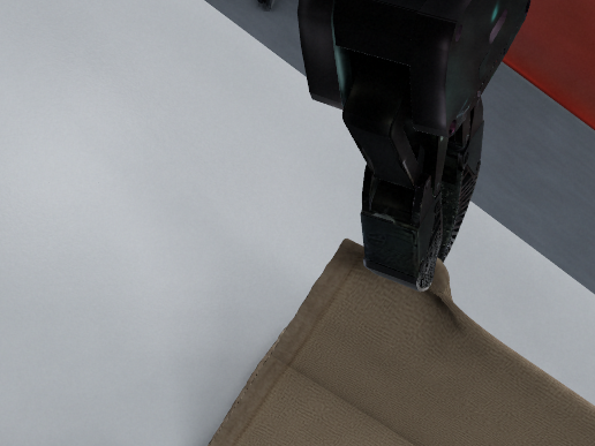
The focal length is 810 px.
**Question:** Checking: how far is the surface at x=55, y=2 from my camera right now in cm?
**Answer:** Approx. 72.6 cm

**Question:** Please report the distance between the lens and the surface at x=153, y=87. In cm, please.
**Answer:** Approx. 70.6 cm

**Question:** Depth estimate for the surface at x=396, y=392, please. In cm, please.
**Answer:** Approx. 45.3 cm

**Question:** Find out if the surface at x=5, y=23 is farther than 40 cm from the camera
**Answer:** Yes

